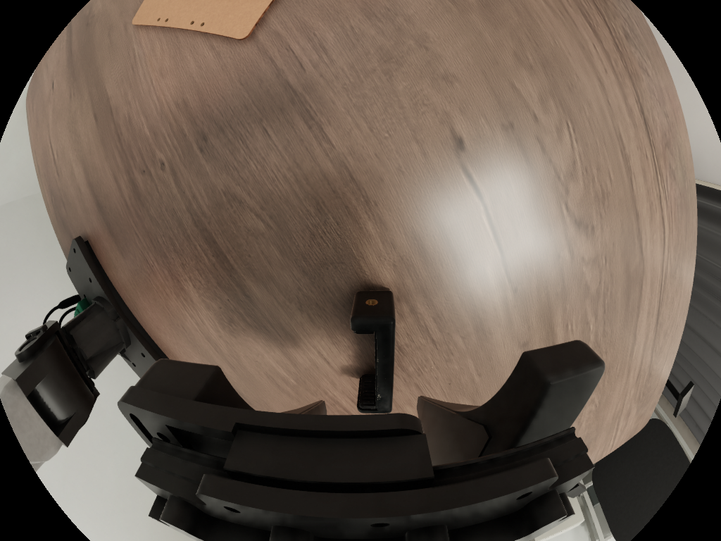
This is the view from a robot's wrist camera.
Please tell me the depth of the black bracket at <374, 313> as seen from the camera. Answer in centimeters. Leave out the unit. 14.0
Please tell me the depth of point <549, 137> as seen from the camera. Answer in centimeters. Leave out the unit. 12.1
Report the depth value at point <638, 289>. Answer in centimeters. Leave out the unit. 15.2
